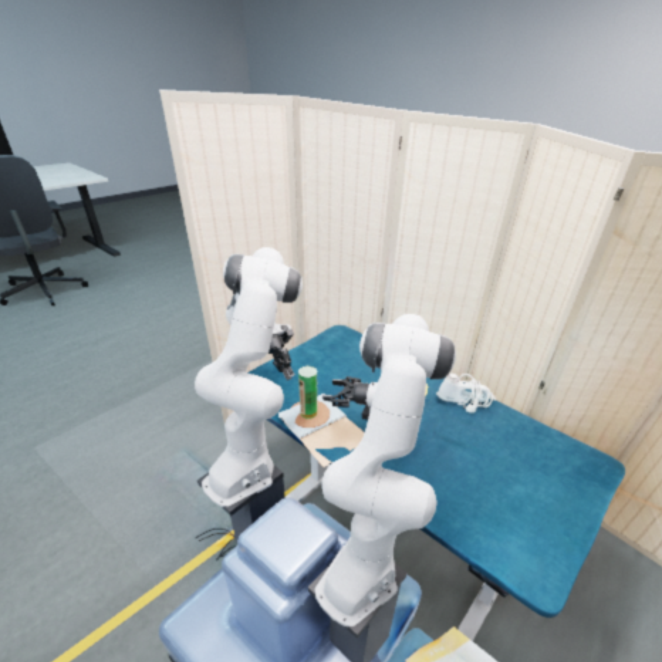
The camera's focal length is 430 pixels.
(1) How much distance separates the camera from the point at x=470, y=404?
Solution: 5.5 feet
(2) How far away from the viewer does the white handheld appliance at x=460, y=395 sit?
Solution: 5.5 feet
(3) The point at x=341, y=259 vs the green canister at x=311, y=409: is the first one nearer the camera? (Y/N)
Solution: N
(4) I'd like the distance from the camera to the point at x=459, y=661.
Solution: 4.3 feet
(5) What is the distance between the camera and the point at x=550, y=380?
Solution: 5.2 feet
(6) Need to know the nearer one: the point at x=469, y=266 or the point at x=260, y=418.
Solution: The point at x=260, y=418
(7) i need the depth for the point at x=625, y=462
Solution: 5.8 feet
